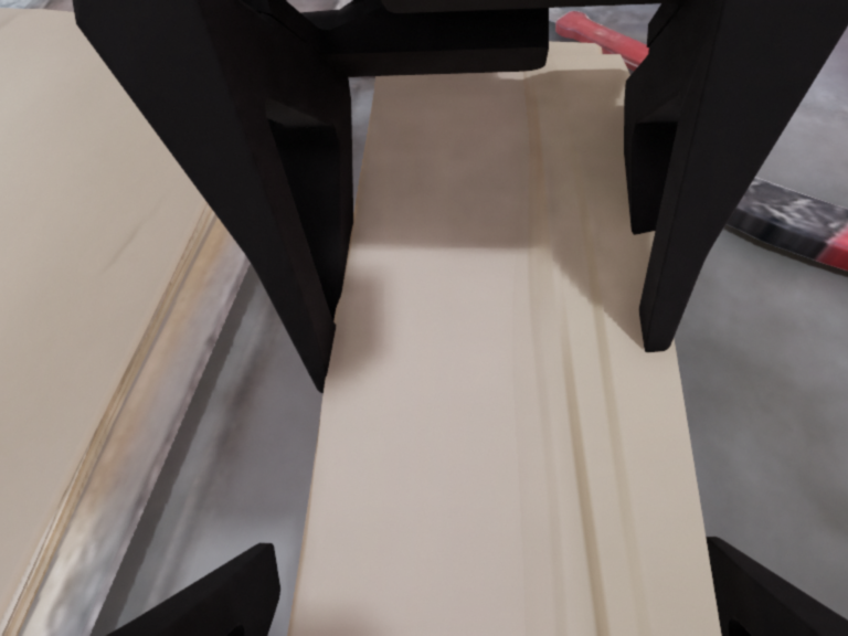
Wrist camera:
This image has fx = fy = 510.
Prompt: What's the approach-axis offset to the long board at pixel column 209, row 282 from the fingertips? Tell me briefly.
Response: 170 mm ahead.

Prompt: Is the long cream slab at pixel column 83, row 470 further left than the gripper is? (yes/no)
Response: Yes.

Prompt: Give the fingertip-relative position of the spot at pixel column 200, row 271, gripper frame. Reply in plain English.
Response: 156 mm left, 22 mm up and 175 mm forward from the fingertips.

